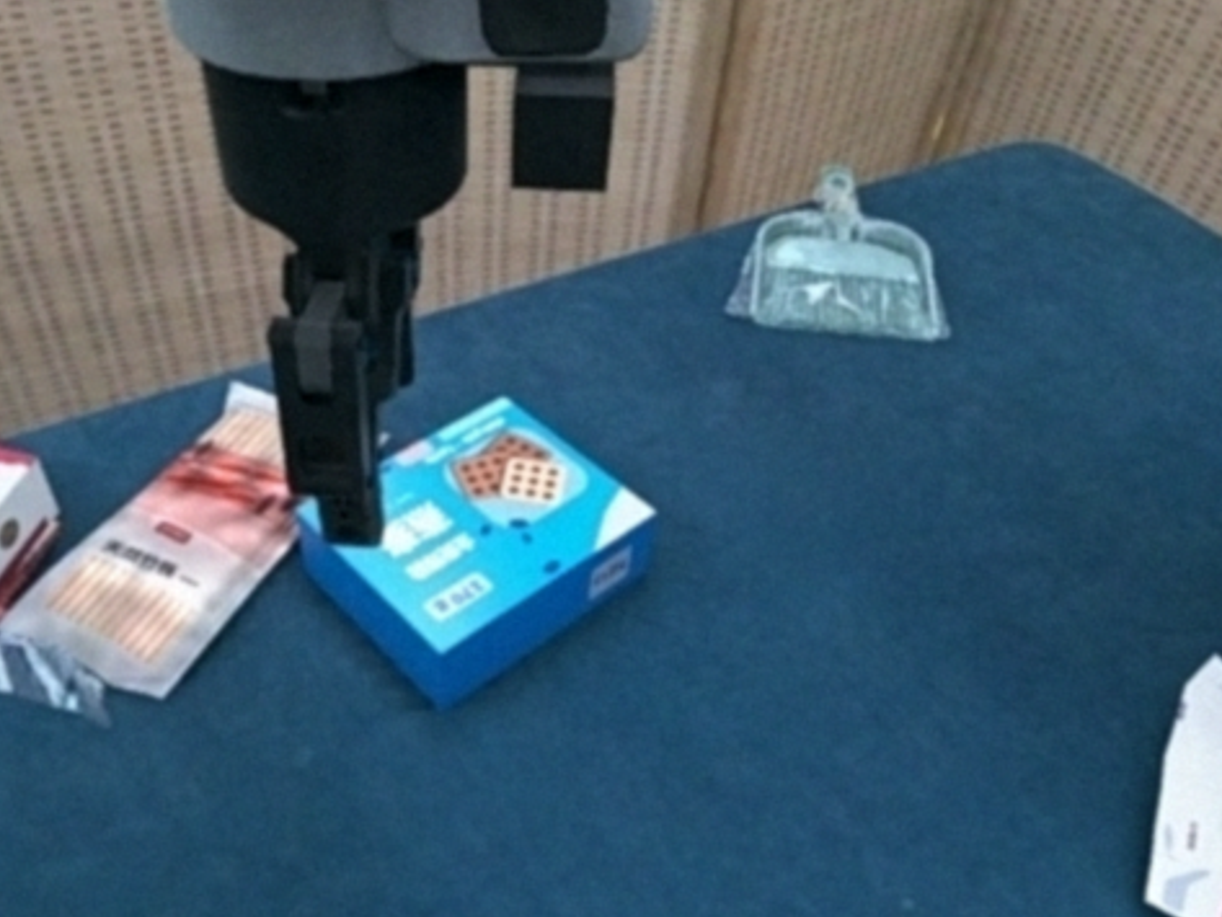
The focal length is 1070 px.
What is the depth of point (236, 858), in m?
0.542
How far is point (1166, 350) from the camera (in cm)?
82.6
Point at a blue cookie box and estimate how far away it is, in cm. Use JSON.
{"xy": [486, 595], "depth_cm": 58.7}
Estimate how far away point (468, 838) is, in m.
0.551
